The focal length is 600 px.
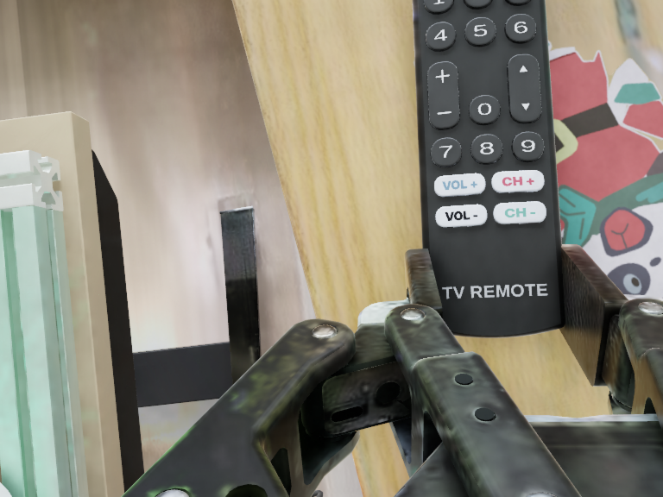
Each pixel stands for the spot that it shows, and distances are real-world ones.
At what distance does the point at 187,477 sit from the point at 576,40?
192mm

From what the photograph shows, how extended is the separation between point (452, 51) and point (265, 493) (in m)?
0.131

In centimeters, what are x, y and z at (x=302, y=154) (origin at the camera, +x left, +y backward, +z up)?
(1.0, -21.2, 3.3)

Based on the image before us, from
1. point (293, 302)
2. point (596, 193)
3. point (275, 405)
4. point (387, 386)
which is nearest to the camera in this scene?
point (275, 405)

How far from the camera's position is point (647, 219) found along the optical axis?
7.89 inches

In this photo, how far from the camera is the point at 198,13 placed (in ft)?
3.990

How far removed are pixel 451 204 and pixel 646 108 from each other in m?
0.092

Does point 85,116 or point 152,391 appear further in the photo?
point 85,116

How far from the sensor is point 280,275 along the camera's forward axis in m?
1.173

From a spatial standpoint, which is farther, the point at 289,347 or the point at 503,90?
the point at 503,90

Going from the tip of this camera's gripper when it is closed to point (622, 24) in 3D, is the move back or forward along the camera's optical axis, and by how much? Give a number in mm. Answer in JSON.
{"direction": "forward", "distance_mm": 36}

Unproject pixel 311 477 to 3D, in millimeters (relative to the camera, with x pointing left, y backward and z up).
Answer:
(4, -114, -44)

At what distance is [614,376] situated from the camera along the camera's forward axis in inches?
5.00

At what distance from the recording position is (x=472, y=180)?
16.1 centimetres

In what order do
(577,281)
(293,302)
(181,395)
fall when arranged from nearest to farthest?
(577,281)
(181,395)
(293,302)

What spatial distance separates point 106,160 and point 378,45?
111.5 cm

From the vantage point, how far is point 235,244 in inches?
41.43

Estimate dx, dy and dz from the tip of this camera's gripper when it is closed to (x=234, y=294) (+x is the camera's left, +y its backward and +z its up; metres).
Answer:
(0.214, -0.879, -0.072)

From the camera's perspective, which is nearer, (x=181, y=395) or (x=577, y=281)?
(x=577, y=281)

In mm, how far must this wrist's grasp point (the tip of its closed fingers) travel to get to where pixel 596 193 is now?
63

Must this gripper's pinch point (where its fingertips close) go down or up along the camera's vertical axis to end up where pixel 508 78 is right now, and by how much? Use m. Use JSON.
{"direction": "up", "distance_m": 0.055}

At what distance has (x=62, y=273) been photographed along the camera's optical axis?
1.410 feet

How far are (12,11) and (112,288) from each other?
40.72 inches

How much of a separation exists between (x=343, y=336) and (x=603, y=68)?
150 mm

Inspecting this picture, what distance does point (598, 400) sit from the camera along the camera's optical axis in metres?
0.199

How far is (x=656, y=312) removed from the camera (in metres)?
0.118

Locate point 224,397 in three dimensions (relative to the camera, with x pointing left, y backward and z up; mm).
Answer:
(18, -102, -25)
